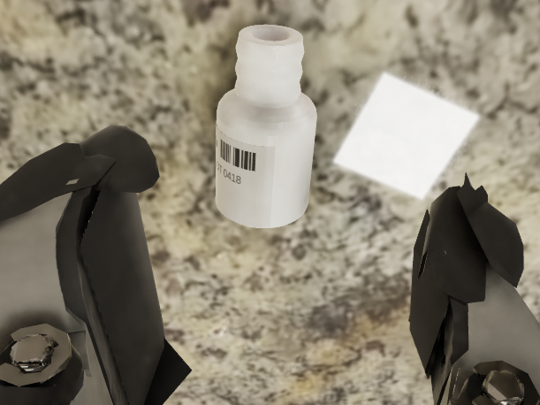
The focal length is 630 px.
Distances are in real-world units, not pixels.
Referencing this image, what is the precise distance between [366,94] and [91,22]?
94mm

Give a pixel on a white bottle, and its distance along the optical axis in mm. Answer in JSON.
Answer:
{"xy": [267, 141], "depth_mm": 191}

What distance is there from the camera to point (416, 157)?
22.9cm

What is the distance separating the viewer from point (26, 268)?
82 mm

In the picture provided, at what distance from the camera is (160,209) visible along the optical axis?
0.246 m

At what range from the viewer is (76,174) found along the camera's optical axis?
9.2 cm

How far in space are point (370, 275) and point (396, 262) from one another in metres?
0.012

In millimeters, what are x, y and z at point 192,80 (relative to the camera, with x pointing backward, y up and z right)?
(-216, 42, -27)

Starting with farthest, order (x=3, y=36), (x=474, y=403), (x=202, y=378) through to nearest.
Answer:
(x=202, y=378) > (x=3, y=36) > (x=474, y=403)

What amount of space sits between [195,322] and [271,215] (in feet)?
0.303

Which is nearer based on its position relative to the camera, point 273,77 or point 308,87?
point 273,77

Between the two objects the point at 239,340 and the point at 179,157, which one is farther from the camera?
the point at 239,340

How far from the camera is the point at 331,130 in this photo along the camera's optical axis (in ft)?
0.736

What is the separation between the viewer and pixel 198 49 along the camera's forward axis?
0.210m

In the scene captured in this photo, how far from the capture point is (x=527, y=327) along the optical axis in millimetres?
97

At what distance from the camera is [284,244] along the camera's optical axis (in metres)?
0.252

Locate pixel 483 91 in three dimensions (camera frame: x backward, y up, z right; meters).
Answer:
(-0.214, 0.038, 0.073)

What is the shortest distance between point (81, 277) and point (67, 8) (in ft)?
0.476
